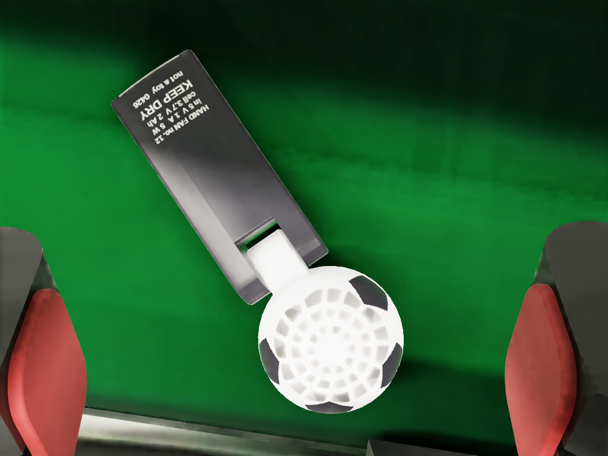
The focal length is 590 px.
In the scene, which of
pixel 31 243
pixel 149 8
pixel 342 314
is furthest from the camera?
pixel 149 8

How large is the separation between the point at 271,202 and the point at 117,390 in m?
0.13

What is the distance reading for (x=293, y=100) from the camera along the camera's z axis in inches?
11.60

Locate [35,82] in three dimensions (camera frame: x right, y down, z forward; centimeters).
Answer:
(-13.2, -7.2, 29.2)

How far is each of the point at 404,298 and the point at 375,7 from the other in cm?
14.7

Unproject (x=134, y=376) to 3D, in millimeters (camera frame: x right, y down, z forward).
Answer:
(-86, 75, 299)

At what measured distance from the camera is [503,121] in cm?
29.8

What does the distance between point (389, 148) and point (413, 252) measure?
54 mm

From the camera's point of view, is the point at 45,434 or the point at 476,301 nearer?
the point at 45,434

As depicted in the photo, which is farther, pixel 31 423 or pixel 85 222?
pixel 85 222

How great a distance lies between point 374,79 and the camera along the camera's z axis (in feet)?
0.97

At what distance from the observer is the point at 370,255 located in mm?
299

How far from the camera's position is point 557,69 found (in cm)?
29.7

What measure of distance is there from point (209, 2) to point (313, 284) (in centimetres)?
15.0

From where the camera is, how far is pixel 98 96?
29.3cm

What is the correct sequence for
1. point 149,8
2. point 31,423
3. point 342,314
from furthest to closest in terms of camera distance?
point 149,8, point 342,314, point 31,423

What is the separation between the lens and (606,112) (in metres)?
0.30

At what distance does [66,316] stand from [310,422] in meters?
0.20

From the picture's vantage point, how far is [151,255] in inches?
11.68

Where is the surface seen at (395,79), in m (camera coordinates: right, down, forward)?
(0.046, -0.074, 0.295)

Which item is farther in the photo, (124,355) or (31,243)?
(124,355)

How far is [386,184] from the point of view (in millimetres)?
298

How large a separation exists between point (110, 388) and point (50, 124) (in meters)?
0.14
